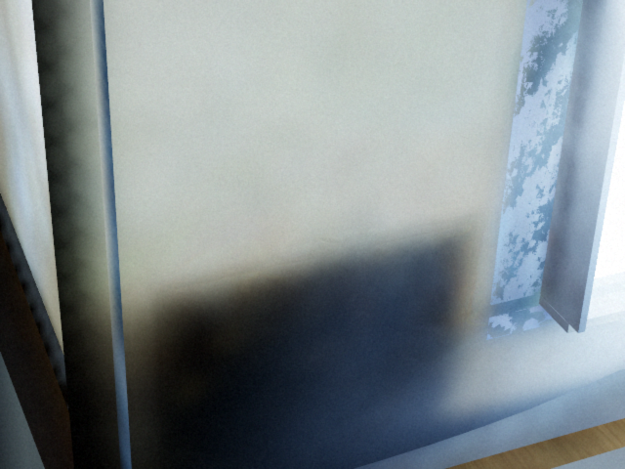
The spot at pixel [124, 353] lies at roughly 271 centimetres from the camera.
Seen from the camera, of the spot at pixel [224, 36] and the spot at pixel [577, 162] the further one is the spot at pixel [577, 162].
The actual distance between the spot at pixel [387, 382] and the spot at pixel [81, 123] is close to 108 centimetres.
